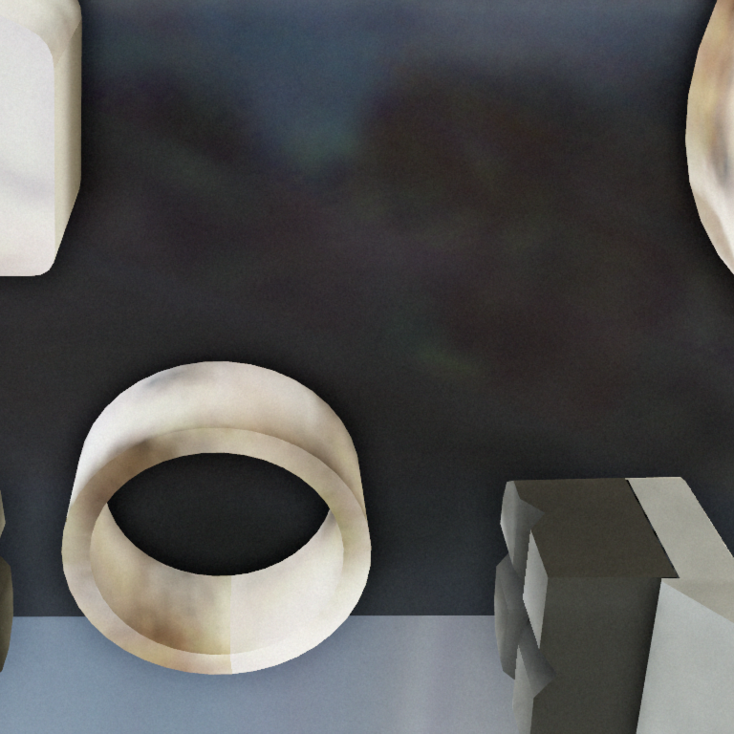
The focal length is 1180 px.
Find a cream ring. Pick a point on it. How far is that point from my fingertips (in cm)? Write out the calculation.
Where the fingertips would meet: at (253, 536), depth ≈ 10.7 cm
Cream ring: at (163, 409), depth ≈ 10.7 cm
Forward = object depth − fingertip depth = 10.7 − 10.7 = 0.0 cm
Right of the fingertips ≈ -0.8 cm
Down from the fingertips ≈ -1.1 cm
Straight-line distance = √(forward² + right² + down²) = √(0.0² + (-0.8)² + (-1.1)²) = 1.4 cm
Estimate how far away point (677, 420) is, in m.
0.118
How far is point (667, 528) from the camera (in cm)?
9.1
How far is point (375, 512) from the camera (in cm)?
12.3
